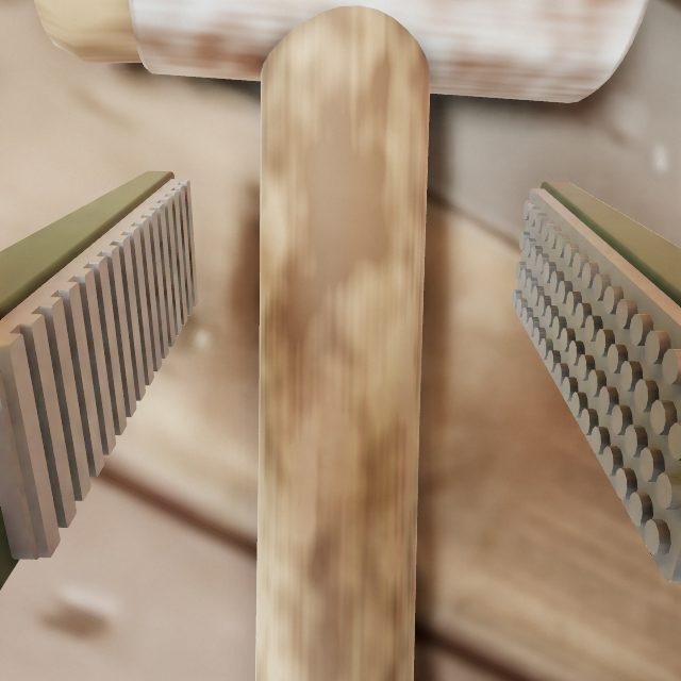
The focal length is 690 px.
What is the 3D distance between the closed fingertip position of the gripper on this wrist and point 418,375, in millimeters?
27

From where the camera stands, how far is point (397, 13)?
0.118 meters

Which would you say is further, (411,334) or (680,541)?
(411,334)

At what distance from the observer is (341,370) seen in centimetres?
11.6

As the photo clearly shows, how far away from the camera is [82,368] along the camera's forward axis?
0.231 feet

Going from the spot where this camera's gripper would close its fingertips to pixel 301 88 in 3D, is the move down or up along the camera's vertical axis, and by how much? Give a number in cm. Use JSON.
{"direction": "up", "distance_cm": 2.6}

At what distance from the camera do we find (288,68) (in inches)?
4.69

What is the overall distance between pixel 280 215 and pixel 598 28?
6.5 cm

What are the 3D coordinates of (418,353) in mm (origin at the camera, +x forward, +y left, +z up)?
(125, -14, -2)

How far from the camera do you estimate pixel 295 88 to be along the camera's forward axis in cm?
11.8

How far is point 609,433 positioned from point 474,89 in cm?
8.4

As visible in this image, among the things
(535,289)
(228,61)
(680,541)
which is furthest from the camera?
(228,61)

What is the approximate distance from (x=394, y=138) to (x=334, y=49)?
0.018 meters

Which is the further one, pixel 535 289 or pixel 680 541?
pixel 535 289

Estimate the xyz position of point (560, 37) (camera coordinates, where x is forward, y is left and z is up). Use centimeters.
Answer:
(12.3, -3.9, 5.4)

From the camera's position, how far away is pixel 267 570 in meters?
0.122

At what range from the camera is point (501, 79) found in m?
0.132

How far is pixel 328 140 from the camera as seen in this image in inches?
4.57

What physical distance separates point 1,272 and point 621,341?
64mm

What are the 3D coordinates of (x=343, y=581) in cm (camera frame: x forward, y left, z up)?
(11.5, 0.0, -4.0)

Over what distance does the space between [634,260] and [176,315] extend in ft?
0.218

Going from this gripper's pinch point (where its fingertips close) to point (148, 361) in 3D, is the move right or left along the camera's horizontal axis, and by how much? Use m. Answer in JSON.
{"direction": "left", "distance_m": 0.028}

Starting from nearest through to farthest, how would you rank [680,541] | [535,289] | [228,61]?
[680,541]
[535,289]
[228,61]

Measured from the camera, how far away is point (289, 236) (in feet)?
0.389

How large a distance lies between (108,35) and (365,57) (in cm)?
4.5

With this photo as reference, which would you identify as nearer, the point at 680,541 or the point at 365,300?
the point at 680,541

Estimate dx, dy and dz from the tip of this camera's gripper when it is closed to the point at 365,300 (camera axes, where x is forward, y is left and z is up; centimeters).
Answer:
(-0.5, -0.2, -1.0)
